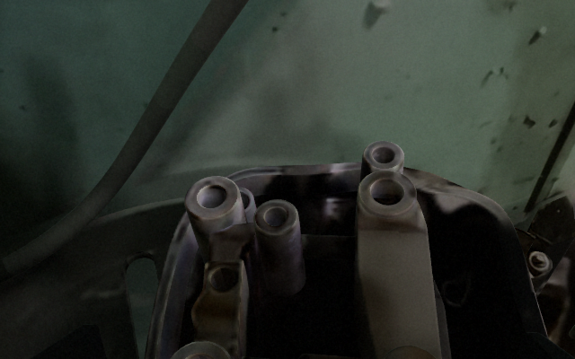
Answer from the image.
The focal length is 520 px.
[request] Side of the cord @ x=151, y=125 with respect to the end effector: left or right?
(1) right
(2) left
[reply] (2) left
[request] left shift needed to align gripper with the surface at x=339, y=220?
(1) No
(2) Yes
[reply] (1) No
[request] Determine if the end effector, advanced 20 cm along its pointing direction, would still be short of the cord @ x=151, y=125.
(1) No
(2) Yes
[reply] (1) No
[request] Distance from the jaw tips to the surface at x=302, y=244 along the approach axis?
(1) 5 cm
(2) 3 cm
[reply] (1) 5 cm
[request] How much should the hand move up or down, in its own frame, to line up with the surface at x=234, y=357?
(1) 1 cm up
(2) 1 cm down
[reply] (2) 1 cm down
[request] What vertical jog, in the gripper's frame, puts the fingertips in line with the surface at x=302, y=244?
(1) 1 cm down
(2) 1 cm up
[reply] (1) 1 cm down
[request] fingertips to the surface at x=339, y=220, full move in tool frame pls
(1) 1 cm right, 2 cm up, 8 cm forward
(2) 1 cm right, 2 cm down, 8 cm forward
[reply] (2) 1 cm right, 2 cm down, 8 cm forward
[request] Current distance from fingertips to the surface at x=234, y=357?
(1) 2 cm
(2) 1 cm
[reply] (1) 2 cm
